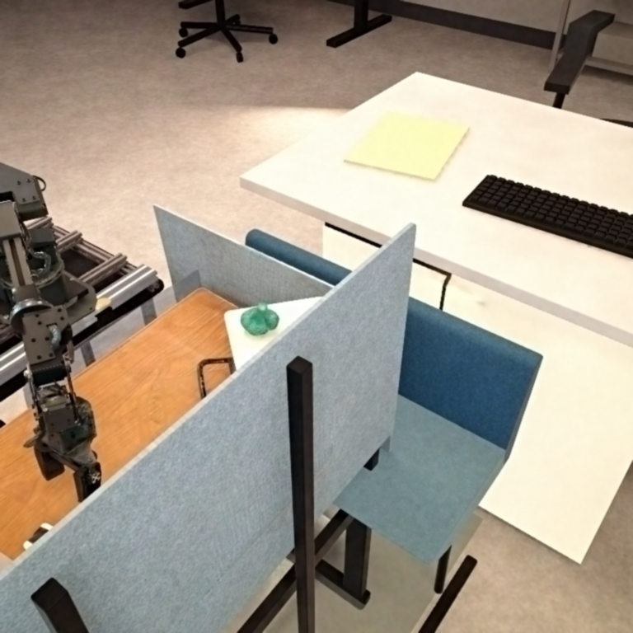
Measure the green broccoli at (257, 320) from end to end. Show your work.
Actual size: about 5.1 cm
Endpoints: (244, 328), (275, 311)
Size in pixels = sqrt((275 - 244)^2 + (328 - 311)^2) = 35 px
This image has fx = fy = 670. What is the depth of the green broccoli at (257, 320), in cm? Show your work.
Depth = focal length * actual size / size in pixels = 670 * 5.1 / 35 = 97.6 cm
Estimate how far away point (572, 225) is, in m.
1.25
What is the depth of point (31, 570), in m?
0.51
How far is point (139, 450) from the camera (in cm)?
93.4
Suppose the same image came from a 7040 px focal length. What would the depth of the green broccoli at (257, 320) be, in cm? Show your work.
Depth = focal length * actual size / size in pixels = 7040 * 5.1 / 35 = 1025.8 cm
